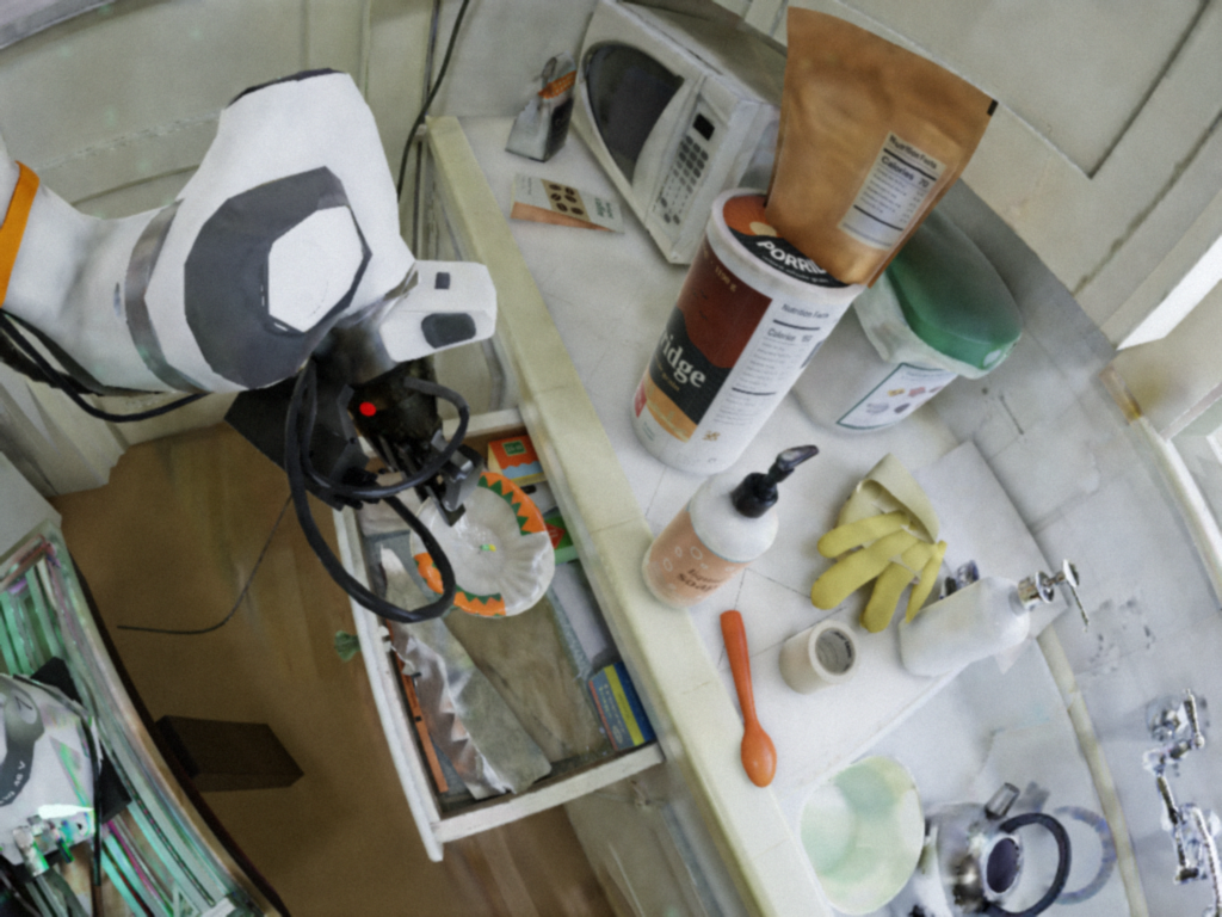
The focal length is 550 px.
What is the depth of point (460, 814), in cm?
41.3
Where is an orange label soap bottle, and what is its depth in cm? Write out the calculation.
Pixel: (691, 564)
Endpoints: (687, 501), (756, 559)
Span in pixels = sqrt((756 - 687)**2 + (559 - 501)**2) = 90 px
True span ~ 6.4 cm
Depth = focal length * true span / span in pixels = 550 * 6.4 / 90 = 39.1 cm
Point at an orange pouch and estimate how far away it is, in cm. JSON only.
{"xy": [874, 160], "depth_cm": 28.2}
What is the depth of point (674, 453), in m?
0.51
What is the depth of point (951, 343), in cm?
44.3
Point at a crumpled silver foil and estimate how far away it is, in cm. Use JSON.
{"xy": [487, 746], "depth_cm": 49.3}
